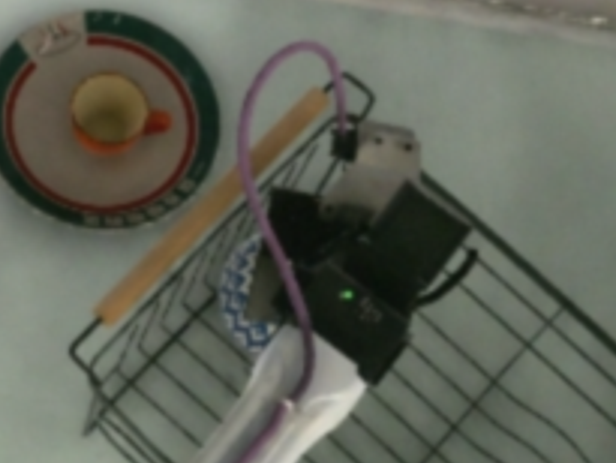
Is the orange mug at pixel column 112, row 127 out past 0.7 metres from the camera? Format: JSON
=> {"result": true}
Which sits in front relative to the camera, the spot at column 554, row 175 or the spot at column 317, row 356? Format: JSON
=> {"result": "spot at column 317, row 356"}
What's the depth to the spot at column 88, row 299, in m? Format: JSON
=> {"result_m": 1.61}
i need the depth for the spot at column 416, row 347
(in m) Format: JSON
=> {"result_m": 1.66}
